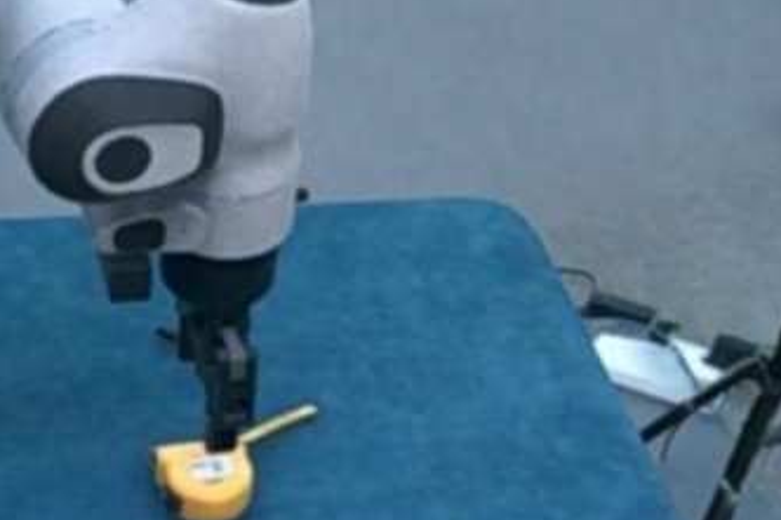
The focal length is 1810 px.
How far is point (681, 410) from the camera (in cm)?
218.5
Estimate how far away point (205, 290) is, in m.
1.121
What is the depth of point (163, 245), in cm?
108.7
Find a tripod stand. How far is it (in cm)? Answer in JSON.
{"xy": [775, 361], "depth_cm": 196.4}
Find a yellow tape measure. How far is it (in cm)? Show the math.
Position in the image: (179, 478)
Edges: (157, 483), (251, 483)
Size in the image = 251 - 157 = 94 px
True size ~ 6.9 cm
Depth = focal length * true size / size in the image = 1810 * 6.9 / 94 = 132.9 cm
